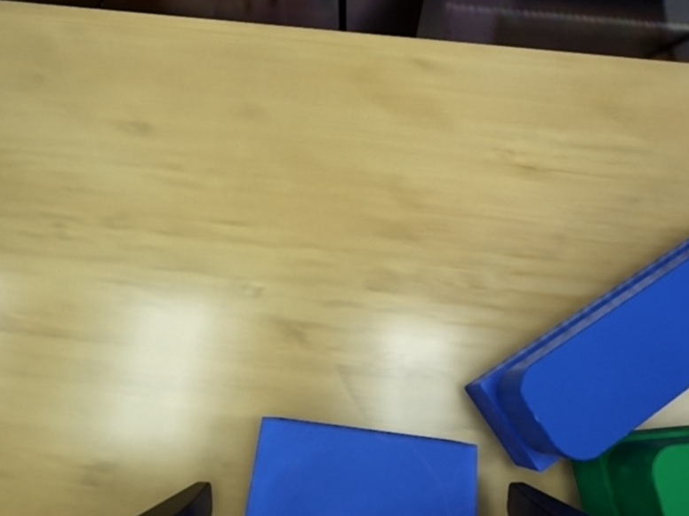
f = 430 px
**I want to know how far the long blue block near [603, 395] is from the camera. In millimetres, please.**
From where the picture was taken, the long blue block near [603, 395] is about 121 millimetres away.

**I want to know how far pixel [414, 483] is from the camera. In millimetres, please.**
From where the picture was taken, pixel [414, 483] is about 120 millimetres away.

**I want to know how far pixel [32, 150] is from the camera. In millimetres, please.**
From where the picture was taken, pixel [32, 150] is about 194 millimetres away.

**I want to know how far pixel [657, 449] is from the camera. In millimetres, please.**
From where the picture was taken, pixel [657, 449] is about 118 millimetres away.

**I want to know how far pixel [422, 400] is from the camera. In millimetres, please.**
From where the picture was taken, pixel [422, 400] is about 158 millimetres away.

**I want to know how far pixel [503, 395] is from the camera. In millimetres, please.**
From where the picture was taken, pixel [503, 395] is about 134 millimetres away.

